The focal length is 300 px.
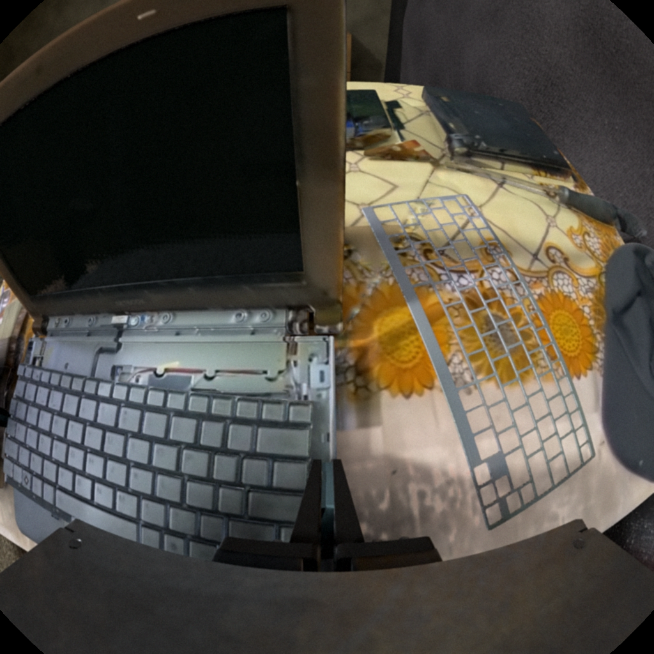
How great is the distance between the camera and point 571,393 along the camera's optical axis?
0.552 ft

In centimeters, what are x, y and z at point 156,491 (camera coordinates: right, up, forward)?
(-9.5, -9.1, 12.9)

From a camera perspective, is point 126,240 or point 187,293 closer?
point 126,240

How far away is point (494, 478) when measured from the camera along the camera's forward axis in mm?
150

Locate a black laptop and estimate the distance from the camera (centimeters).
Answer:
(517, 149), 26.3 centimeters

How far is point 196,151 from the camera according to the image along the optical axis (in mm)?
101

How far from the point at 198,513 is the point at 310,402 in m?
0.087

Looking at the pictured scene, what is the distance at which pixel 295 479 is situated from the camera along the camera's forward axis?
13.2 cm

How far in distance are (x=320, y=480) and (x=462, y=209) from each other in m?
0.247

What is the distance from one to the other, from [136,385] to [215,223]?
0.357ft

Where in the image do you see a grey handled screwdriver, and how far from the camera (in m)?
[623, 218], 0.226 m

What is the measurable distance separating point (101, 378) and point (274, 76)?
7.67 inches

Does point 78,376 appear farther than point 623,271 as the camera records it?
No

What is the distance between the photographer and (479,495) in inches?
5.76

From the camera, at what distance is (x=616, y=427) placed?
0.144 m

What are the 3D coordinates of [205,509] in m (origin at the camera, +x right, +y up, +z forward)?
(-0.064, -0.096, 0.126)

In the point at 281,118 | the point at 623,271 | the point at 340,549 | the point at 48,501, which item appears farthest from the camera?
the point at 623,271

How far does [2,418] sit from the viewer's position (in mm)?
133

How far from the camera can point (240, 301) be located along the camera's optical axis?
16.7 cm
